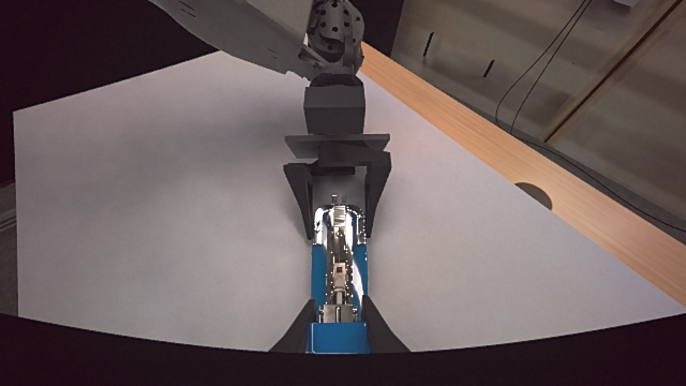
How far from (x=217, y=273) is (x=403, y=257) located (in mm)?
189

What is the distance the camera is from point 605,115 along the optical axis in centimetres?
101.6

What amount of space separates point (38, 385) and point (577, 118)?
1557mm

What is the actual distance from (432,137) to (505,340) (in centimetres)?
24.8

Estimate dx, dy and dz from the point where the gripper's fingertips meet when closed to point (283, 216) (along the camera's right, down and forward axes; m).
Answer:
(-0.066, -0.032, 0.153)

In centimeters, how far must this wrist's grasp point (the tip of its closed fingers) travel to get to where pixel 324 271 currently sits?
10.8

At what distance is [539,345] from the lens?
1.4 cm

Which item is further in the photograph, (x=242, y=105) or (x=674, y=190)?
(x=674, y=190)

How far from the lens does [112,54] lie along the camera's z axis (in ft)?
3.591

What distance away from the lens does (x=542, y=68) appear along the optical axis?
3.550 ft

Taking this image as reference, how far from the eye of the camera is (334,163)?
238 mm

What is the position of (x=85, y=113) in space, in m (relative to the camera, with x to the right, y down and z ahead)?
(-0.395, -0.122, 0.372)

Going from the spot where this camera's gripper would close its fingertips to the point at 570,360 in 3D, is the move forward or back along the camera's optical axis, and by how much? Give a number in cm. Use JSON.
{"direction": "back", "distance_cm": 10.8}

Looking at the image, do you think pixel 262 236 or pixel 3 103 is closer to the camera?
pixel 262 236

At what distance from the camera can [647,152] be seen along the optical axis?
38.53 inches

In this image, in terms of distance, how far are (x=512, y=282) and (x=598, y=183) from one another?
1327 millimetres

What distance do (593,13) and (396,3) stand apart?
30.57 inches

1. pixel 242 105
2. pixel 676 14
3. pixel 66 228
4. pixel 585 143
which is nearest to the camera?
pixel 66 228

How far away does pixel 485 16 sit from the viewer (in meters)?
1.131

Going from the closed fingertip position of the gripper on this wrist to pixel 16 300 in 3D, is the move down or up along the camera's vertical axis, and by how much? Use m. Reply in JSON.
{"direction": "down", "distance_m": 0.304}

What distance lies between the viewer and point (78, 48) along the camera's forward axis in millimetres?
1009

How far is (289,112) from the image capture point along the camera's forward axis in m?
0.380

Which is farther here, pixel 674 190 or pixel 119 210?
pixel 674 190

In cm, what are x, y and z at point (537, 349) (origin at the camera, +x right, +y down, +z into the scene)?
(1.1, 0.9, 1.4)

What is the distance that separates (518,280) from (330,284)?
185 millimetres

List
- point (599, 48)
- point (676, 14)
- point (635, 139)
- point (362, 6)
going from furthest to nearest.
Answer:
point (362, 6), point (635, 139), point (599, 48), point (676, 14)

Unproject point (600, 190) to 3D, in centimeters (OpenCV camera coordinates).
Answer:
(115.2, -1.2, 108.4)
